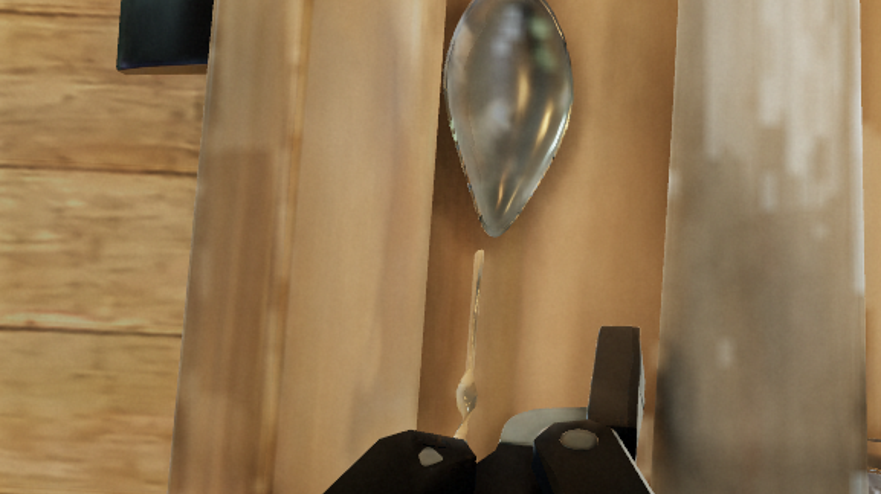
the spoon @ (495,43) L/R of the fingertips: Left
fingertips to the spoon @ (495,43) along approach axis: 4.8 cm
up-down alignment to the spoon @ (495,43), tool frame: 5.2 cm up
